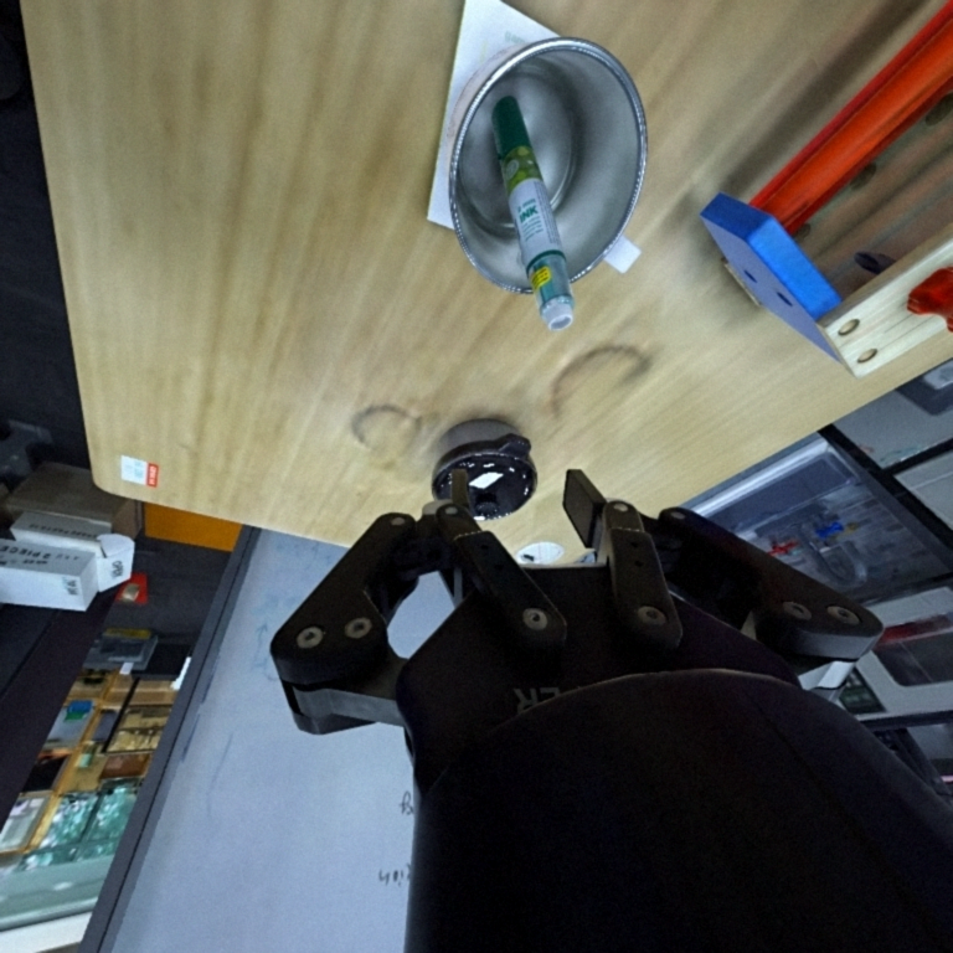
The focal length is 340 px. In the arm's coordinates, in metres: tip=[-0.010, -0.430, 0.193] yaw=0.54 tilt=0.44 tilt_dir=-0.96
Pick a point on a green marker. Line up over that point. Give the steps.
Green marker: at (531, 227)
Spot straight below the gripper: (480, 305)
Gap right in the image: about 0.013 m
Gap up in the image: about 0.082 m
Image right, in the arm's axes = (cos(yaw), sin(yaw)) = (cos(0.54), sin(0.54)) = (0.858, 0.514)
Image up, in the arm's axes = (-sin(yaw), cos(yaw)) = (-0.514, 0.858)
Move = gap right * image right + gap up * image up = 0.013 * (0.858, 0.514) + 0.082 * (-0.514, 0.858) = (-0.031, 0.077) m
New position = tip + move = (-0.010, -0.430) + (-0.031, 0.077) = (-0.041, -0.353) m
Length of the move = sqrt((-0.031)^2 + 0.077^2) = 0.083 m
Already lined up (within 0.02 m)? 0.083 >= 0.02, so no
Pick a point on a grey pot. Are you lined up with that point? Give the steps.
Grey pot: at (472, 431)
Spot straight below the gripper: (480, 305)
Gap right in the image: about -0.006 m
Gap up in the image: about -0.126 m
Image right, in the arm's axes = (cos(yaw), sin(yaw)) = (cos(0.54), sin(0.54)) = (0.858, 0.514)
Image up, in the arm's axes = (-sin(yaw), cos(yaw)) = (-0.514, 0.858)
Move = gap right * image right + gap up * image up = -0.006 * (0.858, 0.514) + (-0.126) * (-0.514, 0.858) = (0.060, -0.111) m
New position = tip + move = (-0.010, -0.430) + (0.060, -0.111) = (0.050, -0.541) m
Length of the move = sqrt(0.060^2 + (-0.111)^2) = 0.126 m
Lined up (within 0.02 m)? 0.126 >= 0.02, so no
